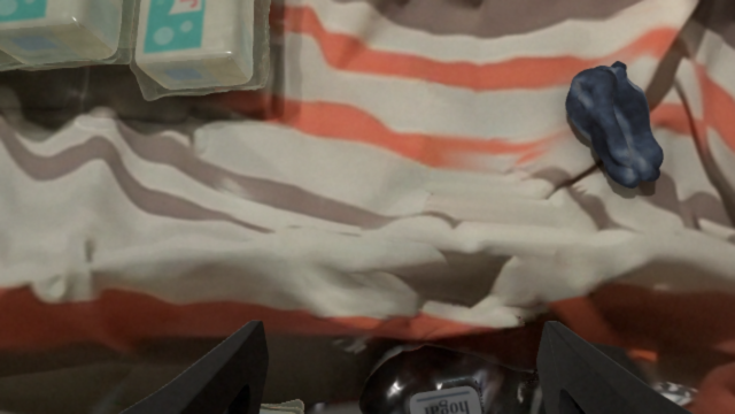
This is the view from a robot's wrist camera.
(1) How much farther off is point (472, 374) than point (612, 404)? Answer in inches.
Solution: 8.9 inches
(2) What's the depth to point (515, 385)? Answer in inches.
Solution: 11.8 inches
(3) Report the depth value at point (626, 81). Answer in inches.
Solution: 9.9 inches
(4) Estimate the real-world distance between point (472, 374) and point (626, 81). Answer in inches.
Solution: 7.9 inches
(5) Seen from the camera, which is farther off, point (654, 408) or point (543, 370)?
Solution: point (543, 370)
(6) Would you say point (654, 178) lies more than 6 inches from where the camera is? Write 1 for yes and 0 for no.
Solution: 1
